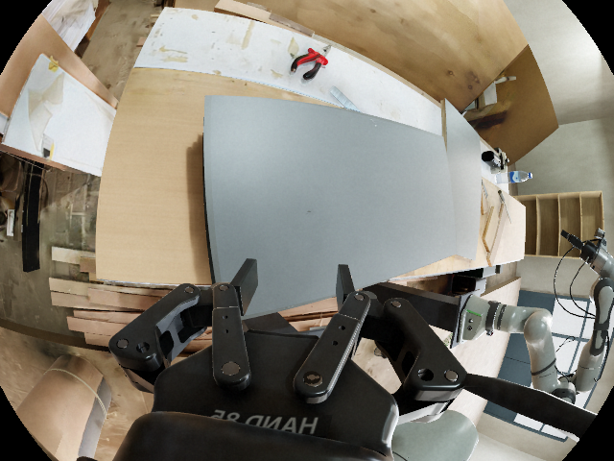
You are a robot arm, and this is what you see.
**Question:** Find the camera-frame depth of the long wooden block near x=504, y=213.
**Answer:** Roughly 1007 mm

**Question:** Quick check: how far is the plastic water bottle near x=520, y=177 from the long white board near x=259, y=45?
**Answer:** Roughly 1261 mm

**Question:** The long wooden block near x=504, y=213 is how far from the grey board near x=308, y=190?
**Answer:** Roughly 1282 mm

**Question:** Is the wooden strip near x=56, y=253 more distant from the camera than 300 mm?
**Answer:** Yes

